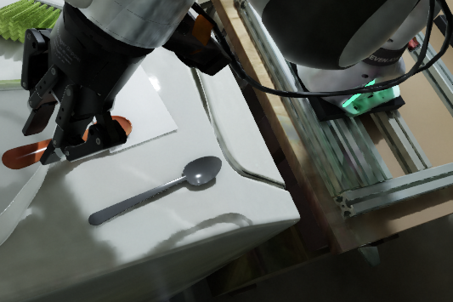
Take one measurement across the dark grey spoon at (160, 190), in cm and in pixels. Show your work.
Actual span ≈ 17.7 cm
Opposite edges: (92, 225), (221, 160)
Apparent span = √((221 - 92)² + (225 - 160)²) = 144 px
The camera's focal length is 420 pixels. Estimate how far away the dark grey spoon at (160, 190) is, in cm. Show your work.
Distance from the camera = focal length × actual span / apparent span = 420 × 17.7 / 144 = 51.6 cm
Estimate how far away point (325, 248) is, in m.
1.067
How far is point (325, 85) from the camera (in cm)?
74.1
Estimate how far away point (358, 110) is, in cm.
76.5
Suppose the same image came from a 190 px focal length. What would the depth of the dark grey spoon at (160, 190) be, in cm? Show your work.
Distance from the camera = focal length × actual span / apparent span = 190 × 17.7 / 144 = 23.4 cm
